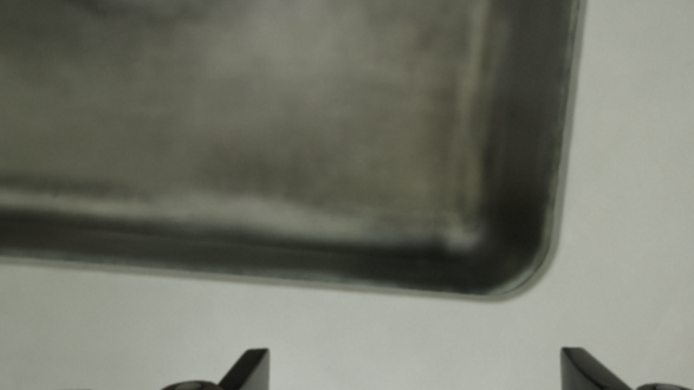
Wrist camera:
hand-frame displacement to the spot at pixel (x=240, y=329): Left 0.10 m, then down 0.04 m, then forward 0.24 m.
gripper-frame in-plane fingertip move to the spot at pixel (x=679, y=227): Right 0.23 m, then up 0.03 m.
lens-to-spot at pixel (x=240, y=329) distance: 0.38 m.
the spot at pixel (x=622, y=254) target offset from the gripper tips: Right 0.18 m, then up 0.01 m, then forward 0.28 m.
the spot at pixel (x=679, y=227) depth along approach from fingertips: 0.29 m.
